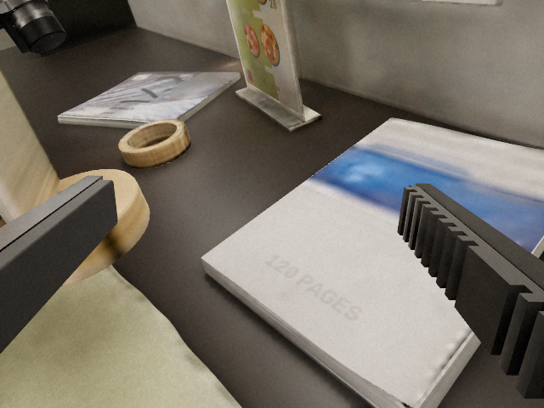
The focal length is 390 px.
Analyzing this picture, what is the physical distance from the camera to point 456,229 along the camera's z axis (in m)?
0.071

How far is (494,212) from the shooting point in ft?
1.070

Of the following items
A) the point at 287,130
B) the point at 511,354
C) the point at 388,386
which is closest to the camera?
the point at 511,354

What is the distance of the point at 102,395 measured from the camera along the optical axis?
278mm

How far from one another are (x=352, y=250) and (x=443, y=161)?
0.504 ft

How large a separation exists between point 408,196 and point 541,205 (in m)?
0.292

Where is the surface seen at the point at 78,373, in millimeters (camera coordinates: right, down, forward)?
(-146, 128, 297)

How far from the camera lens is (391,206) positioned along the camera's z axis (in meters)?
0.357

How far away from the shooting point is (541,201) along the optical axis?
322mm

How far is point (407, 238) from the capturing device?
94 millimetres

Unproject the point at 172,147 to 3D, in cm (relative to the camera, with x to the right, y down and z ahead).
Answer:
(-14.1, -8.0, 55.8)

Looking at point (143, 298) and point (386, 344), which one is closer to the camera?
point (386, 344)

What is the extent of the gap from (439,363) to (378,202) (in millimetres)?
168

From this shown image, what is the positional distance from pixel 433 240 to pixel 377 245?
0.252m

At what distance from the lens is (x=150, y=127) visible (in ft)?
2.027

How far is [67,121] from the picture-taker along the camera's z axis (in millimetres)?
776

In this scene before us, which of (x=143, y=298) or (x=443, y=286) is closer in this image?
(x=443, y=286)
